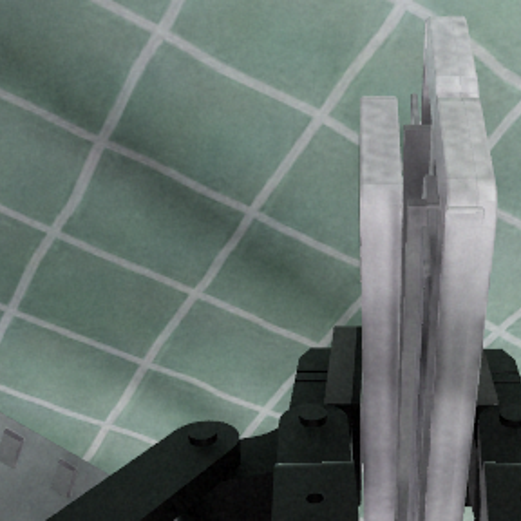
> What forward distance along the approach axis separates the fingertips from pixel <89, 469>? Use centimeters.
3.6 centimetres.
> What's the left-right and up-down distance between where the gripper is pointing and pixel <89, 469>? Use centimeters.
Left 8.3 centimetres, down 4.6 centimetres.
> Up or down from the gripper's aim in the wrist cam: how far to pixel <84, 464>? Use centimeters.
Down 4.5 centimetres.
> would 6 centimetres of forward travel leave the gripper short of pixel <84, 464>
No.
> How far does pixel <84, 464> sit to either side of the jaws? Use centimeters.
Left 8.5 centimetres.
